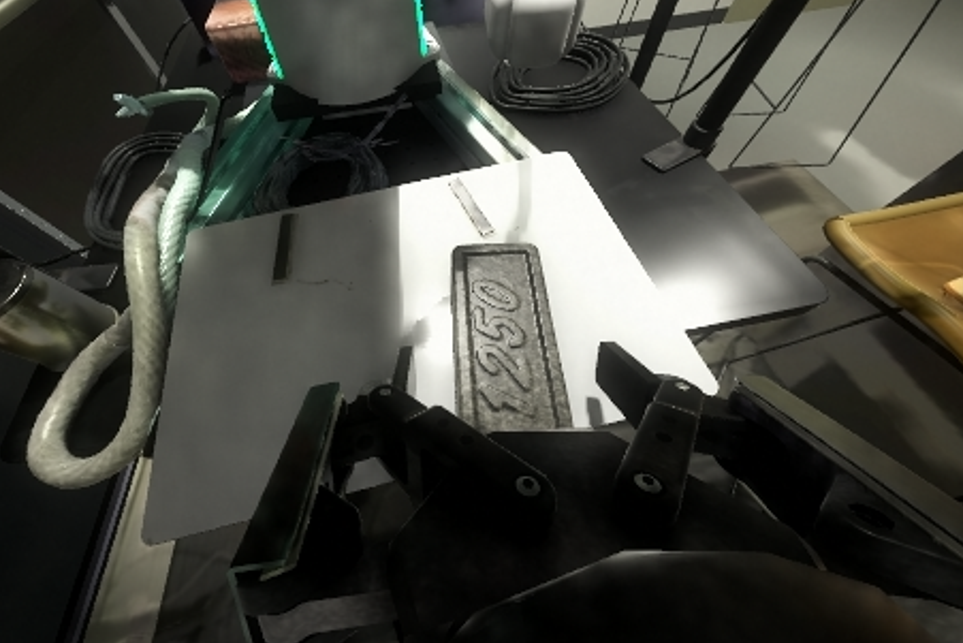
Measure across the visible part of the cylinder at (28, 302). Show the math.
True size ≈ 6.2 cm
Opposite edges: (10, 354), (40, 271)
Size in pixels = √((40 − 10)² + (354 − 271)²) = 88 px
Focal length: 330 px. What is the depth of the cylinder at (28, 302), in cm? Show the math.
Depth = focal length × true size ÷ size in pixels = 330 × 6.2 ÷ 88 = 23.2 cm
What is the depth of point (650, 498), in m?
0.067
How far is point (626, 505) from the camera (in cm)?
6.9
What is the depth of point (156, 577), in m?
0.967
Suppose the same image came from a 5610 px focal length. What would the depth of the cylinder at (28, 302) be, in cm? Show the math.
Depth = focal length × true size ÷ size in pixels = 5610 × 6.2 ÷ 88 = 395.2 cm
